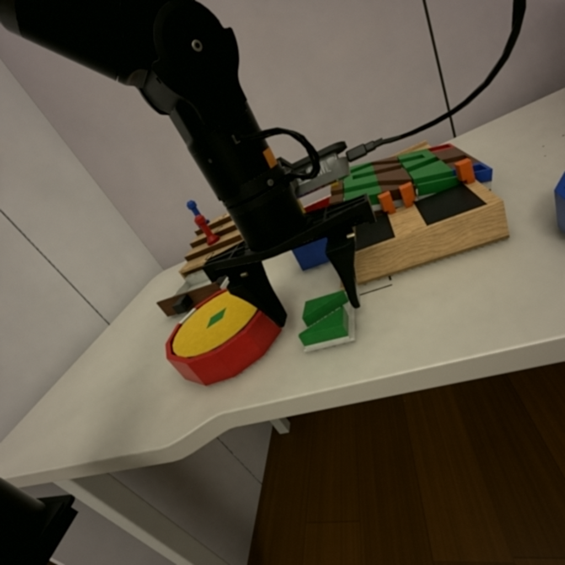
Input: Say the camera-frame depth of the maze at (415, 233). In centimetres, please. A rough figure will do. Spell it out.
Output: thirty-two centimetres
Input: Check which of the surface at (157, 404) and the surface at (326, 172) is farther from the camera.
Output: the surface at (157, 404)
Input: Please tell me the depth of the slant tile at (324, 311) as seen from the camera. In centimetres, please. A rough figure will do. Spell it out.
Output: thirty-three centimetres
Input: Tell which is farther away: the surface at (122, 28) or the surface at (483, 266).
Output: the surface at (483, 266)
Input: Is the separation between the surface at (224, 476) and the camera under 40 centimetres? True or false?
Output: false
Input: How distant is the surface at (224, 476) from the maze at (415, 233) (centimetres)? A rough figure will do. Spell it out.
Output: ninety centimetres
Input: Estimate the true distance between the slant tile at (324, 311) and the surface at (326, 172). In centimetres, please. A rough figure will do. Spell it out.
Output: fourteen centimetres
